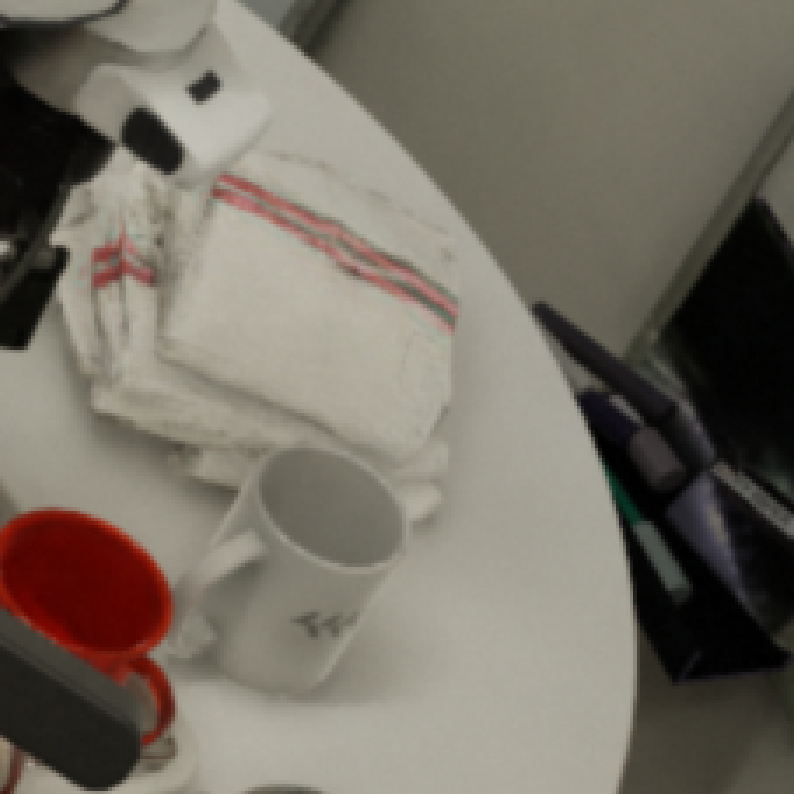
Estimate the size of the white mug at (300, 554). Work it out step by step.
Physical span: about 12.3 cm
Edge pixels: (221, 674), (362, 462)
Span in pixels = sqrt((362 - 221)^2 + (674 - 462)^2) = 255 px
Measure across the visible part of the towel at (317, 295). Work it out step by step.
Physical span: about 15.9 cm
Edge pixels: (164, 226), (451, 356)
Span in pixels = sqrt((451 - 164)^2 + (356 - 226)^2) = 315 px
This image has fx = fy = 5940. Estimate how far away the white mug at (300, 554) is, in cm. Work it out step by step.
Distance from the camera = focal length * physical span / span in pixels = 5940 * 12.3 / 255 = 286.5 cm
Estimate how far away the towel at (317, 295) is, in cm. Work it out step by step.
Distance from the camera = focal length * physical span / span in pixels = 5940 * 15.9 / 315 = 299.8 cm
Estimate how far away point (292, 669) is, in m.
2.855
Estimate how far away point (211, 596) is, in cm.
285.4
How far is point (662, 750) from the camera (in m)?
3.384
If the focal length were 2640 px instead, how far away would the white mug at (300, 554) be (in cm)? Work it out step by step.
Distance from the camera = focal length * physical span / span in pixels = 2640 * 12.3 / 255 = 127.3 cm
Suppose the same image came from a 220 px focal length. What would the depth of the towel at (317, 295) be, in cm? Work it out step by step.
Distance from the camera = focal length * physical span / span in pixels = 220 * 15.9 / 315 = 11.1 cm
